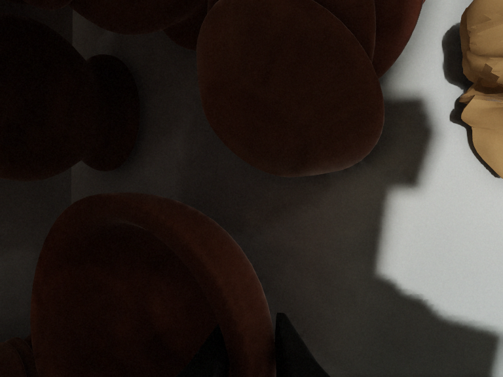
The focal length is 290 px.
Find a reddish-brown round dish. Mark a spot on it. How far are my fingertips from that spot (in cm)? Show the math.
Where the fingertips would meet: at (253, 327), depth ≈ 10.7 cm
Reddish-brown round dish: at (291, 111), depth ≈ 7.3 cm
Ahead = object depth − fingertip depth = 7.3 − 10.7 = -3.4 cm
Right of the fingertips ≈ 0.9 cm
Down from the fingertips ≈ -7.1 cm
Total distance = √(ahead² + right² + down²) = √((-3.4)² + 0.9² + (-7.1)²) = 7.9 cm
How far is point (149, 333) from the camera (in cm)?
14.5
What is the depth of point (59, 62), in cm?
13.8
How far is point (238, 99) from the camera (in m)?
0.080
